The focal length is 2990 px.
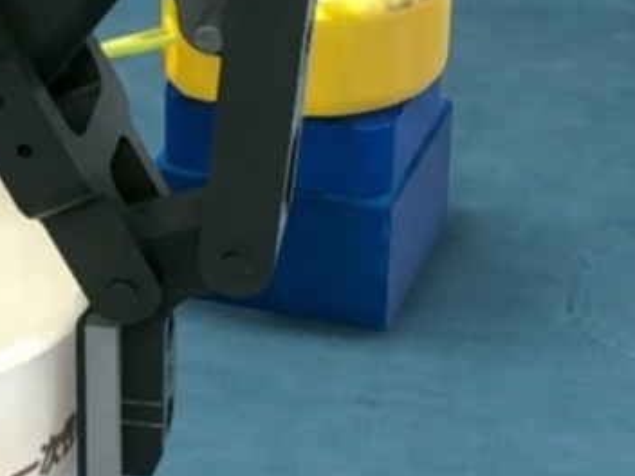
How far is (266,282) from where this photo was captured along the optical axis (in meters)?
0.467

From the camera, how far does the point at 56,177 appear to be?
0.456m

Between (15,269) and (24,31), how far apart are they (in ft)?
0.258

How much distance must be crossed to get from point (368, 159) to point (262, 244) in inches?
10.14

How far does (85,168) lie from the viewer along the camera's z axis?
0.458m

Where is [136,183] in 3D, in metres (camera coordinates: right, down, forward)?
(-0.029, -0.009, 0.483)

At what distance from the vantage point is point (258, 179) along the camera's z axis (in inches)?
18.02

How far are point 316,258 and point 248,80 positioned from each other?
0.937 ft

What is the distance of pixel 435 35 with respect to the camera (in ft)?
2.372

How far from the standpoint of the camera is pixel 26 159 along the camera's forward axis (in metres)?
0.455

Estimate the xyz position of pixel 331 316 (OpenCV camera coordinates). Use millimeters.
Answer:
(3, 19, 740)

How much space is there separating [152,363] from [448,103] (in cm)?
29.9

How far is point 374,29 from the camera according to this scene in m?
0.708

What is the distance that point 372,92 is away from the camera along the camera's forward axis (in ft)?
2.349

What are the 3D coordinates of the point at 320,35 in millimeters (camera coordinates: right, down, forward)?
(1, -48, 705)

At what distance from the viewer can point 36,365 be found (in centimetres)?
47.4
